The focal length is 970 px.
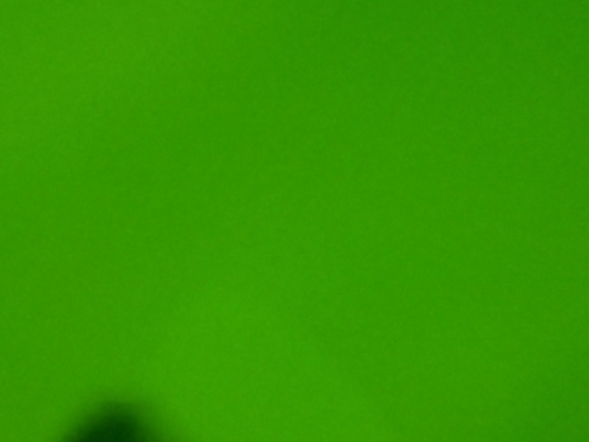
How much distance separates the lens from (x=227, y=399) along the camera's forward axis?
0.127 m

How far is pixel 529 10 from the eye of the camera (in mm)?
146

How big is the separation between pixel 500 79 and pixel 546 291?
1.29 inches

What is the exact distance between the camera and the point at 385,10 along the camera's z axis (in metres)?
0.148

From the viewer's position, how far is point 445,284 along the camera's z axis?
0.133m

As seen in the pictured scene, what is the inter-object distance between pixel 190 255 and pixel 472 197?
40 millimetres

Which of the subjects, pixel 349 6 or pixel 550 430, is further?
pixel 349 6

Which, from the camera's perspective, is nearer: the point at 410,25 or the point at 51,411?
the point at 51,411

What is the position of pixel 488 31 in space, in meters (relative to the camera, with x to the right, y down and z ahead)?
(0.029, -0.029, 0.145)

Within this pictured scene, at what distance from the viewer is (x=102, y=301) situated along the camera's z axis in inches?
5.21

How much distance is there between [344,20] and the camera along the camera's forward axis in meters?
0.148

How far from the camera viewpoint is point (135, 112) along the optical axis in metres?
0.144

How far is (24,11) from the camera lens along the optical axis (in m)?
0.153

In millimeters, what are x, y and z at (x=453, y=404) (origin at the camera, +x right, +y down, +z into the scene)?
(21, 24, 127)

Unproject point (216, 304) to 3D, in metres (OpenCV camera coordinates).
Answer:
(-0.011, 0.011, 0.132)

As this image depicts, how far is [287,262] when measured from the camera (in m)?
0.135

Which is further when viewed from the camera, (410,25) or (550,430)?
(410,25)
